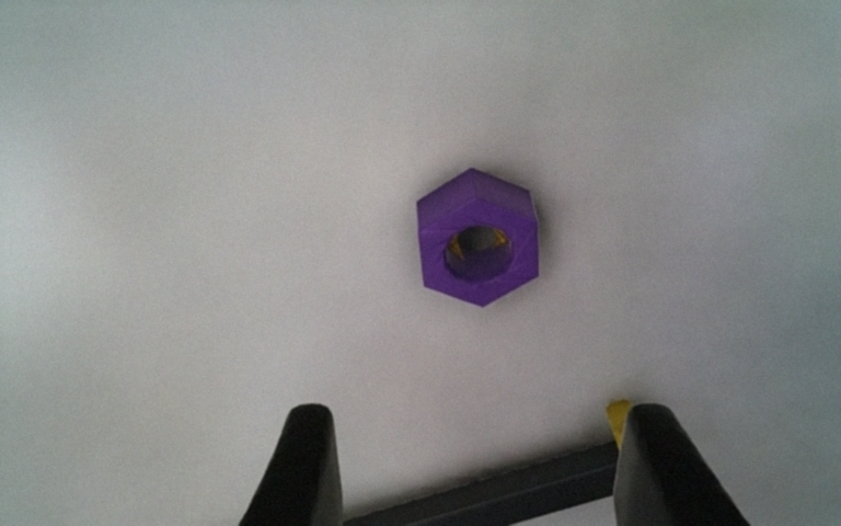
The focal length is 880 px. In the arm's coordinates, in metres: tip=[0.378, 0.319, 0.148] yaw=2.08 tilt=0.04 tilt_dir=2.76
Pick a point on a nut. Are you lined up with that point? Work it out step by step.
Nut: at (471, 203)
Spot straight below the gripper: (453, 240)
Gap right in the image ≈ 0.002 m
Gap up in the image ≈ 0.015 m
Image right, in the arm's axes = (cos(yaw), sin(yaw)) = (cos(2.08), sin(2.08)) = (-0.487, 0.873)
Image up, in the arm's axes = (-sin(yaw), cos(yaw)) = (-0.873, -0.487)
Move = gap right × image right + gap up × image up = 0.002 × (-0.487, 0.873) + 0.015 × (-0.873, -0.487) = (-0.014, -0.006) m
Goal = tip + move = (0.378, 0.319) + (-0.014, -0.006) = (0.364, 0.313) m
Distance to move = √((-0.014)² + (-0.006)²) = 0.015 m
Lined up (within 0.02 m)? 0.015 < 0.02, so yes
